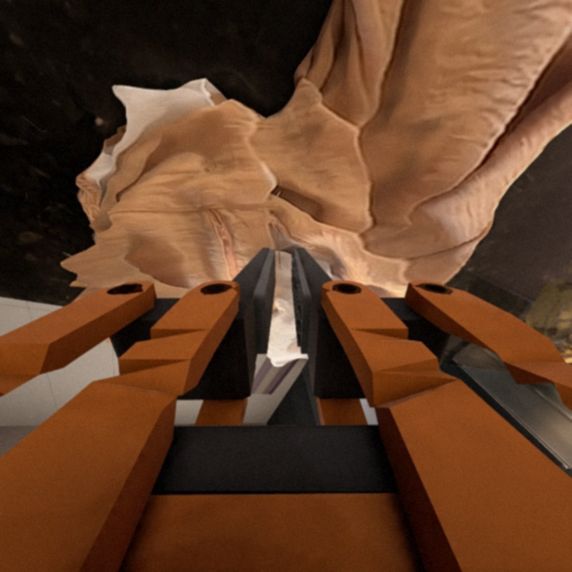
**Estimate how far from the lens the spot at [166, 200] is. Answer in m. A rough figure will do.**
0.12 meters

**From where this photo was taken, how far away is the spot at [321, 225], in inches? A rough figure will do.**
5 inches

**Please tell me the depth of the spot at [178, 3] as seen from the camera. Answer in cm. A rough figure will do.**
11 centimeters

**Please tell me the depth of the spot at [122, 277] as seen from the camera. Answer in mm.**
122 millimeters

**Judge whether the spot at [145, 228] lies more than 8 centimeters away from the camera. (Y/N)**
Y

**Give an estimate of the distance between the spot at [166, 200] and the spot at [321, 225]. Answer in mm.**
96 millimeters

